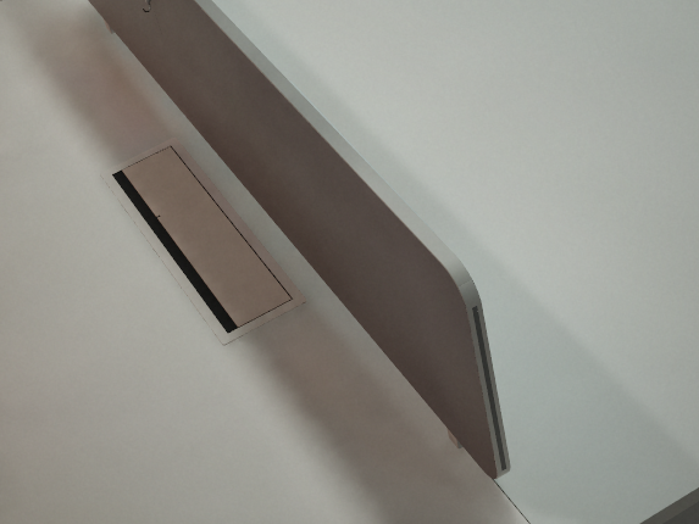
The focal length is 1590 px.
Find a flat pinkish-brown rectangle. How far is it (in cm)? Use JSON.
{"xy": [244, 269], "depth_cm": 202.0}
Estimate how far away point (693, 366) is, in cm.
179.9
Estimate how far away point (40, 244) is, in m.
2.118
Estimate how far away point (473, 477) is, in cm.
173.7
